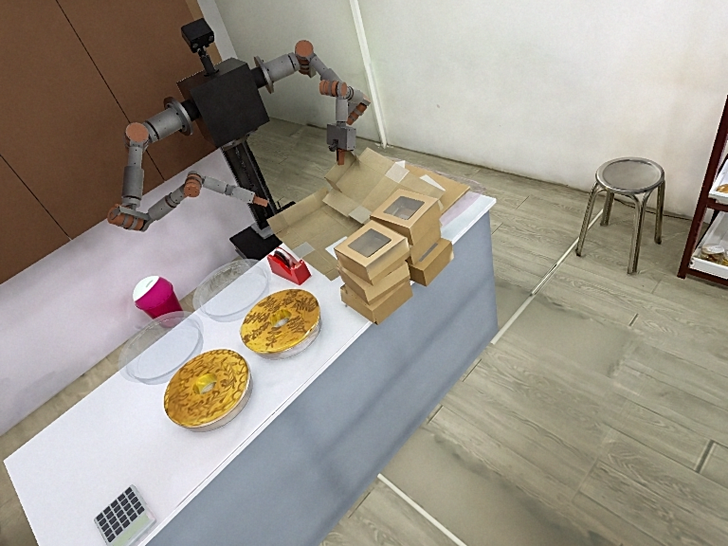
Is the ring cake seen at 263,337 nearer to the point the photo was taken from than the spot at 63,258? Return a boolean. True
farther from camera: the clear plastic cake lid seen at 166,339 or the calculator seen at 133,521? I'd go with the clear plastic cake lid.
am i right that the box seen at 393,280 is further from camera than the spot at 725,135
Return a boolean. False
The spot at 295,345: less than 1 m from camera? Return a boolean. False
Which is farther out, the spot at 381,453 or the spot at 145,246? The spot at 145,246 is farther.
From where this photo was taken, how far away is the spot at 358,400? Close to 1.74 m.
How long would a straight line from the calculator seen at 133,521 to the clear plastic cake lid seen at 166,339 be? Somewhere around 0.65 m.
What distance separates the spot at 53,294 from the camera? It's 2.66 m away.
